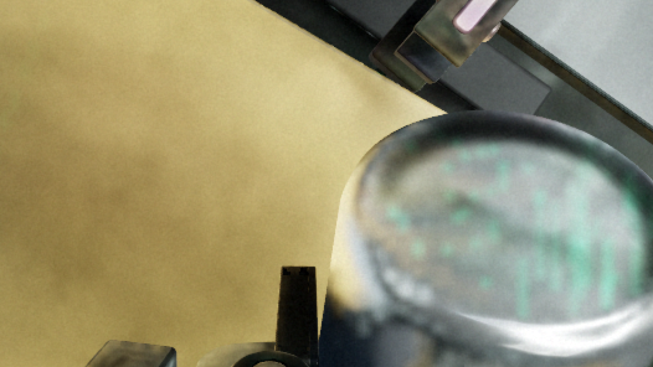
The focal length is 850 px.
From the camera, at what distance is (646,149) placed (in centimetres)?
103.5

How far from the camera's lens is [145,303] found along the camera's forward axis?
28.3cm

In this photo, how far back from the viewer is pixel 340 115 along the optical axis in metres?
0.279

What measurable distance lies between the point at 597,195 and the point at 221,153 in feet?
0.555

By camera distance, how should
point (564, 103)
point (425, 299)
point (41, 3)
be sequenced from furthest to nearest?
point (564, 103) > point (41, 3) > point (425, 299)

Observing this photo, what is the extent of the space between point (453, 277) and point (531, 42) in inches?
6.53

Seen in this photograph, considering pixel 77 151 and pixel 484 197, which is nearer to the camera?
pixel 484 197

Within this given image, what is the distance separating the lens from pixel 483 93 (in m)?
0.994

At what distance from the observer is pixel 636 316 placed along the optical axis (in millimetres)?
113

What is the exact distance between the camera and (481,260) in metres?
0.118

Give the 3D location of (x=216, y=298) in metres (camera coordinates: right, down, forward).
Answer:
(-0.037, 0.038, 0.283)

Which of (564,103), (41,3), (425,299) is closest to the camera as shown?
(425,299)

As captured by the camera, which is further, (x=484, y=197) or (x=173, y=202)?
(x=173, y=202)

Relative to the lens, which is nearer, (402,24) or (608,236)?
(608,236)

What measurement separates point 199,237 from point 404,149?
158 mm

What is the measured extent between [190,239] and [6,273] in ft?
0.206

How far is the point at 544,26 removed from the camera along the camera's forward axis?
0.264 meters

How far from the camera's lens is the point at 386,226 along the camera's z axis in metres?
0.122

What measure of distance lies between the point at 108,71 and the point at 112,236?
2.16 inches

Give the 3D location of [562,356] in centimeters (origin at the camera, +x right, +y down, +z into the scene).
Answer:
(3.0, 2.2, 11.0)

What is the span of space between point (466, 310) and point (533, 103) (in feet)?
3.014

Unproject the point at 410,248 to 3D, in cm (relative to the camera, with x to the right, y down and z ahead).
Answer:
(1.2, 0.9, 11.9)

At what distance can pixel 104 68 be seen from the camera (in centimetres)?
27.7
